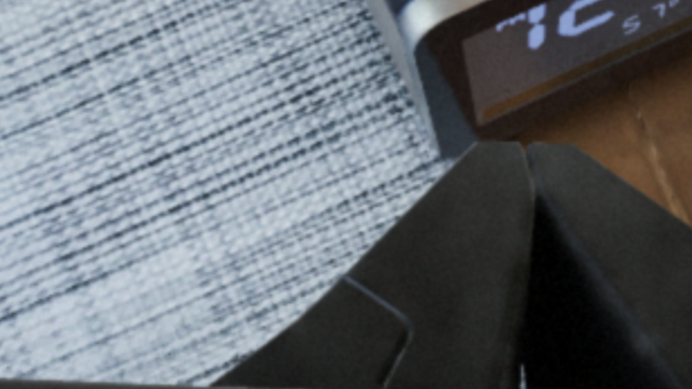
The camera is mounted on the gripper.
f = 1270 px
Q: camera to the spot at pixel column 486, row 248 distance pls
(in mm) Digits only.
A: 82
Q: Out of the spot at pixel column 596, row 131 and the spot at pixel column 654, row 369, which is closer in?
A: spot at pixel column 654, row 369
Q: how far away is the spot at pixel column 243, row 149 from the camera in this shot
(in mm) Digits only.
A: 280
Q: I need the depth offset of the spot at pixel column 187, row 354 relative to the spot at pixel column 457, row 230, please. (in mm) Digits only.
A: 191
Q: Estimate the camera's range to the spot at pixel column 70, row 61. (in mm) Digits only.
A: 284
Q: From the spot at pixel column 70, row 61, how far is the spot at pixel column 187, row 354? (in mm) Digits only.
A: 70
